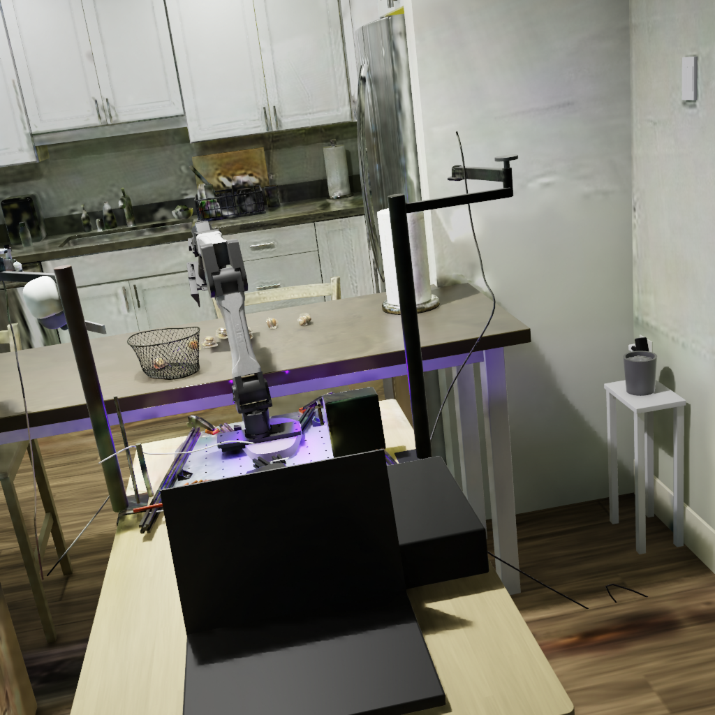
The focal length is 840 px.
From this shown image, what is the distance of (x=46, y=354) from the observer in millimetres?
2620

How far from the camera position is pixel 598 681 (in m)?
2.267

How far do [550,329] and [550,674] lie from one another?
1.877 meters

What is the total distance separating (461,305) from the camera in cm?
257.6

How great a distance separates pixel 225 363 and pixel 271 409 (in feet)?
1.554

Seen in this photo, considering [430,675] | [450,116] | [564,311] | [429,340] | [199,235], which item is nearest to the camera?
[430,675]

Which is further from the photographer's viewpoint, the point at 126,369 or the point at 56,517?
the point at 56,517

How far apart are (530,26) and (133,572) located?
2.008 meters

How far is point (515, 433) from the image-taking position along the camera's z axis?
3.033 metres

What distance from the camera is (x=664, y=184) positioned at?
8.499 ft

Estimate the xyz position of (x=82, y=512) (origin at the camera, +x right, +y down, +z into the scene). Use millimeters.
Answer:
(-1175, 663, 3579)

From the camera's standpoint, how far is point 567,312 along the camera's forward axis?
2918 millimetres

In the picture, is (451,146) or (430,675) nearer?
(430,675)

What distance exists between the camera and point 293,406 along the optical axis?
2.759 m

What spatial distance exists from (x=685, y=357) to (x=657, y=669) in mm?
946

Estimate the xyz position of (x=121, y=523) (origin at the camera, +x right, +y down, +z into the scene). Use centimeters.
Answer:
(-49.6, 34.8, 176.0)

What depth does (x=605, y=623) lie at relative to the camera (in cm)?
248.9

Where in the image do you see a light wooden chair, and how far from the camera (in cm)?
(335, 292), 297.8 cm
